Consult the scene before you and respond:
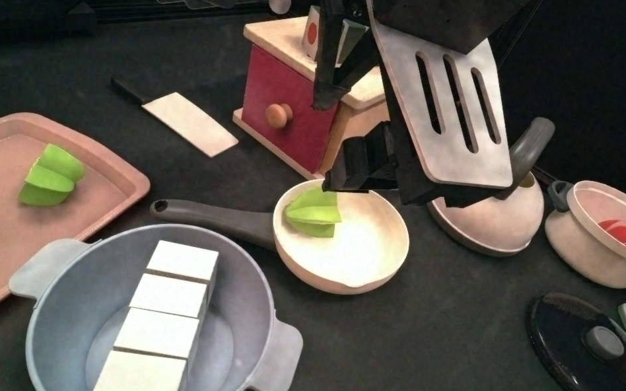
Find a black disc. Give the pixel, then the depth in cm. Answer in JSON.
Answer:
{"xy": [583, 336], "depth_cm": 31.7}

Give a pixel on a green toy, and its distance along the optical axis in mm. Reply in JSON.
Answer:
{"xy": [49, 168], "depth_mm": 275}

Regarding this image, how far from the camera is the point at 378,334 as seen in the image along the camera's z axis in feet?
0.935

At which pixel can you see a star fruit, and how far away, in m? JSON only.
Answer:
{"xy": [313, 203], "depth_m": 0.318}

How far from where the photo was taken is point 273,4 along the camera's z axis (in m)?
0.091

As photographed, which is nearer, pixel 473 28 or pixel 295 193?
pixel 473 28

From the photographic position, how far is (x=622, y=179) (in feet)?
1.512

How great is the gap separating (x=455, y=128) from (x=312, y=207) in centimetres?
19.3

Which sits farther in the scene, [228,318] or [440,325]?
[440,325]

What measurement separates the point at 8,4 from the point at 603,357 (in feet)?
2.234

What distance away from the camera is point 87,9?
1.512 feet

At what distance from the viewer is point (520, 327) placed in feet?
1.069

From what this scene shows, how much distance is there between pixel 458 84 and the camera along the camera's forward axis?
0.149 metres

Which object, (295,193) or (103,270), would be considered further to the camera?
(295,193)

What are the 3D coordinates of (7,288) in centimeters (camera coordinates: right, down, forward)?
(-18.4, 5.6, 22.6)

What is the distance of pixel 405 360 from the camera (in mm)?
276

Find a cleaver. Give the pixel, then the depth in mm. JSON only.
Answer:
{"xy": [216, 141], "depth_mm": 393}

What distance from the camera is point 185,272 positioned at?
0.716 ft

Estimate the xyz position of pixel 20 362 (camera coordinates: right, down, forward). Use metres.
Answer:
(-0.166, 0.095, 0.213)

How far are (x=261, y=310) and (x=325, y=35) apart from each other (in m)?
0.166

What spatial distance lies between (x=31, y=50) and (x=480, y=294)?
546mm
